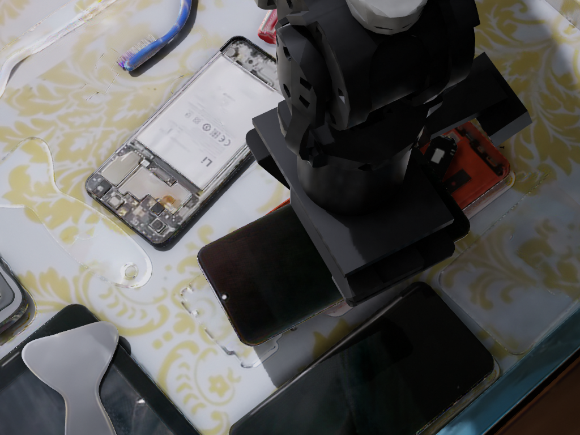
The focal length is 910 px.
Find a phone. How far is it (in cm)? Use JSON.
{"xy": [234, 85], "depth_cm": 65.8}
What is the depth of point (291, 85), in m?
0.369
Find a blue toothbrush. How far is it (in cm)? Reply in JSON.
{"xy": [142, 50], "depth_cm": 66.7}
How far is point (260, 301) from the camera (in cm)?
55.7
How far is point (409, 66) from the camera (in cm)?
35.5
